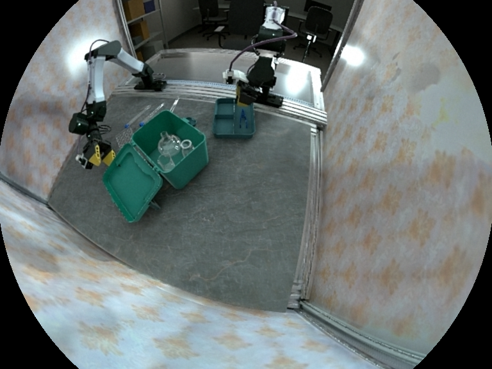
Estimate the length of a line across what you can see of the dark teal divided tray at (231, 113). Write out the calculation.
Real span ≈ 15.7 cm
Edge pixels: (213, 118), (254, 118)
Apparent span = 254 − 213 = 41 px
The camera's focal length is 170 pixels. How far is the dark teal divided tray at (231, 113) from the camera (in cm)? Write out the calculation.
Depth = focal length × real span / apparent span = 170 × 15.7 / 41 = 65.1 cm
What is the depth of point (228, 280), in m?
0.412
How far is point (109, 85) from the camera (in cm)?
69.4
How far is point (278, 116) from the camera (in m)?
0.671
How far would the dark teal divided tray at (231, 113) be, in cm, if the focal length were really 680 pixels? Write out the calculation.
Depth = focal length × real span / apparent span = 680 × 15.7 / 41 = 260.4 cm
